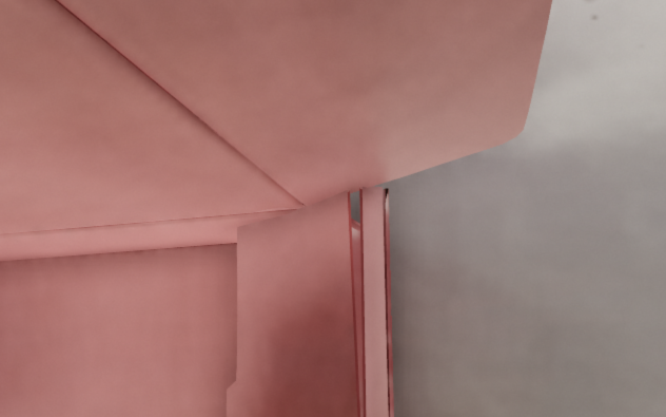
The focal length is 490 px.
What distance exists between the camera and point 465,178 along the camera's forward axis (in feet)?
0.43

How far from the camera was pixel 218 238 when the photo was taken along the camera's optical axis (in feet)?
0.42

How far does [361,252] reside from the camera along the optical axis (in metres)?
0.08

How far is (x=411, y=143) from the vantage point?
0.223ft

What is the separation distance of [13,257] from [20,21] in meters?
0.14

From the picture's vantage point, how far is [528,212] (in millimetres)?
126

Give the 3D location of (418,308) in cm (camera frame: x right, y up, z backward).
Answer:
(2.2, -2.5, -12.6)

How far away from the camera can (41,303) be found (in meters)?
0.15

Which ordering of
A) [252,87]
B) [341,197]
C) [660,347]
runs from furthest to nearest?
1. [660,347]
2. [341,197]
3. [252,87]

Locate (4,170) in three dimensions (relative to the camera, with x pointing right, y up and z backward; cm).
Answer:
(-4.8, 0.6, -7.0)

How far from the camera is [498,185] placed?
0.13 m

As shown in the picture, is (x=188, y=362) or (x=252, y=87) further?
(x=188, y=362)

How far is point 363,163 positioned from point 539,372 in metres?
0.07

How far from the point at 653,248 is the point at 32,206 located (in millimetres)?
132

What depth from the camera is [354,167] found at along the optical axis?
0.07 m

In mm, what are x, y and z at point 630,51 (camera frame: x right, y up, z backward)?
(76, 40, -130)

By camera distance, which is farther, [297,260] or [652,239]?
[652,239]

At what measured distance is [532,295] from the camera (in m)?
0.12

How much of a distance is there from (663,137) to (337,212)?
0.09 m

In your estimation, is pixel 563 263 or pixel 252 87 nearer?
pixel 252 87

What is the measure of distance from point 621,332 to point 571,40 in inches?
2.95

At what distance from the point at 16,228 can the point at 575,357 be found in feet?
0.42

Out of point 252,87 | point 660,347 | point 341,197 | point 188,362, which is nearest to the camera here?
point 252,87
